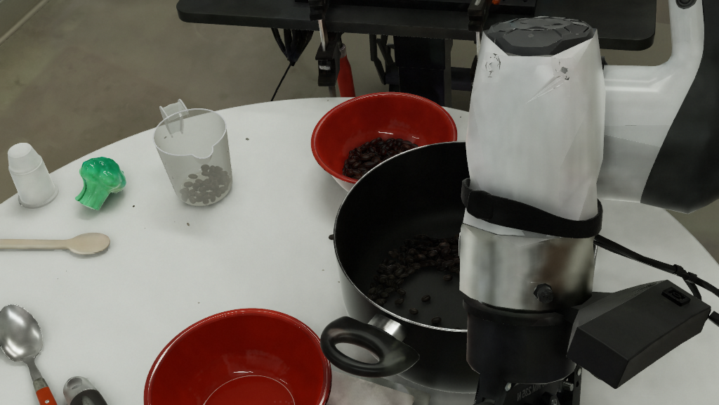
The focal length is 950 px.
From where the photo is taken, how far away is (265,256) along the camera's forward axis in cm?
101.8

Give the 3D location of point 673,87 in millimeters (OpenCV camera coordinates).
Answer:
(208, -76, 631)

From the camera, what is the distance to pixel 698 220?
200.6cm

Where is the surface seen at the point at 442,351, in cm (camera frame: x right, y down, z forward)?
(7.0, 12.7, 81.3)

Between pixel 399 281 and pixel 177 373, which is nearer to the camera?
pixel 177 373

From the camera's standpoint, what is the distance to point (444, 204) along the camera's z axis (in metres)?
1.017

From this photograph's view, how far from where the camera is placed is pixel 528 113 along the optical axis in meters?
0.572

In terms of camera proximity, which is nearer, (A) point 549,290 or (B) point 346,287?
(A) point 549,290

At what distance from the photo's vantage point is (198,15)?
4.015 ft

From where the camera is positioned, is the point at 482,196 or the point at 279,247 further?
the point at 279,247

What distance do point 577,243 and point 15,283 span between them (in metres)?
0.665

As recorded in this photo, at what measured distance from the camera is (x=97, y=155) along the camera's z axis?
1.168 metres

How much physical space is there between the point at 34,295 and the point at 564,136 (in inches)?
25.60

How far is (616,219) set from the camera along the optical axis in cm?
101.4

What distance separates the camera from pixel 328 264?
3.287 ft

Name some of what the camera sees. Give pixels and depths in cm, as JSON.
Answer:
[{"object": "metal spoon", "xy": [18, 342], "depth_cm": 95.4}, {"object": "wooden spoon", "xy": [89, 246], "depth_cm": 105.0}, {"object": "green broccoli", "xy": [101, 171], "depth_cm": 107.6}, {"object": "red bowl", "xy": [397, 107], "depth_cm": 111.9}, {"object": "white shaker", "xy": [32, 189], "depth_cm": 109.2}, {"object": "translucent measuring cup", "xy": [201, 144], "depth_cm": 110.8}]

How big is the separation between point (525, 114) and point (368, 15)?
2.110 feet

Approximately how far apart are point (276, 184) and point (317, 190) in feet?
0.164
